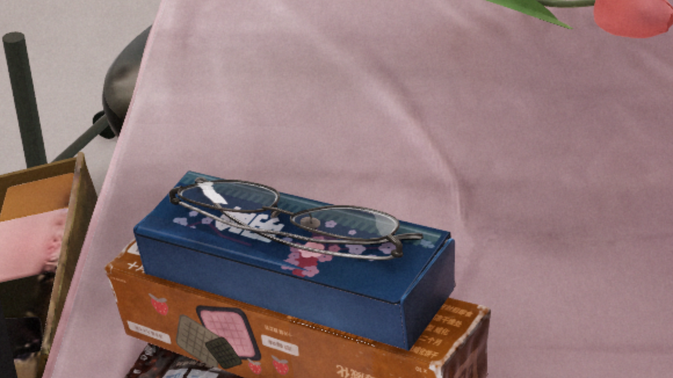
I need to know: is the dark cylindrical bar at x=28, y=108 over 3300 mm from the camera? (Y/N)
Answer:
N
please estimate depth for the brown cookie box at x=251, y=333
(in mm)
Answer:
It's 700 mm away.
Work out how far the dark blue glasses case at x=397, y=314 is from the camera's viewpoint. (in mm)
Answer:
Somewhere near 639 mm.
Taking the spot at x=427, y=349 as the reference, how far behind it is the red tulip at x=626, y=5 in depth, in mm?
Answer:
It's 173 mm farther away.
Say the depth of the spot at x=420, y=364. (in mm)
Answer:
It's roughly 646 mm from the lens.
is the spot at x=37, y=130 nearer to camera compared to the wire frame glasses at x=382, y=227
(Y/N)
Answer:
N
What's the camera's distance to the spot at x=176, y=215, in mm?
Answer:
It's about 711 mm away.
